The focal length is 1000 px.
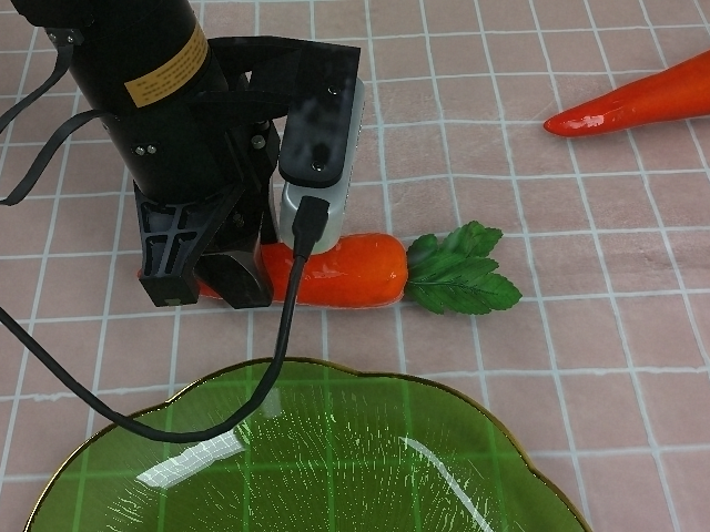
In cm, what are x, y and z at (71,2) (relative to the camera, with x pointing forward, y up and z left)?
(36.3, 9.6, 10.4)

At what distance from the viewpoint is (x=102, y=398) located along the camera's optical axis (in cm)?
50.2

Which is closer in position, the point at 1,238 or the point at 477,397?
the point at 477,397

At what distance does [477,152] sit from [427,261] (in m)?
0.127

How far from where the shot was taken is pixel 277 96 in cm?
40.8

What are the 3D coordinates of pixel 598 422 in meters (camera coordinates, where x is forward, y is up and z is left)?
(0.493, -0.077, -0.120)

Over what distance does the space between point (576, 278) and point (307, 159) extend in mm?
221

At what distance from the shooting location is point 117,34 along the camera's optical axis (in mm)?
380

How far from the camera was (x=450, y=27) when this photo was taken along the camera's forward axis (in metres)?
0.701

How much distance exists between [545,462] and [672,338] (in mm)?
106

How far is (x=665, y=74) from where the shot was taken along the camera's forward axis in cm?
61.5

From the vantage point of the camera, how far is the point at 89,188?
60.0cm

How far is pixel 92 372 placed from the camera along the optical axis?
51.2cm

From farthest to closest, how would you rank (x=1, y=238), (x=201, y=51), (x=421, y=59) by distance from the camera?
(x=421, y=59)
(x=1, y=238)
(x=201, y=51)

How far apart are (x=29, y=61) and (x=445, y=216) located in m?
0.315

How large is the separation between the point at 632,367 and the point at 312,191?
22.1 cm

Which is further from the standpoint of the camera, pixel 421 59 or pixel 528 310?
pixel 421 59

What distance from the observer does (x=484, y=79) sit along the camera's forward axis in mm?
660

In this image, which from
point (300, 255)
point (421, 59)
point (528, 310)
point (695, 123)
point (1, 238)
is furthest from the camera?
point (421, 59)

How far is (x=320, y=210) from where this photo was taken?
1.233 feet

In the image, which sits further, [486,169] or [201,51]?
[486,169]

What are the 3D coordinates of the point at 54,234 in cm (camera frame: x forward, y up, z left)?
(57.6, 1.8, 17.4)

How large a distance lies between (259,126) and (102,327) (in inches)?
6.14
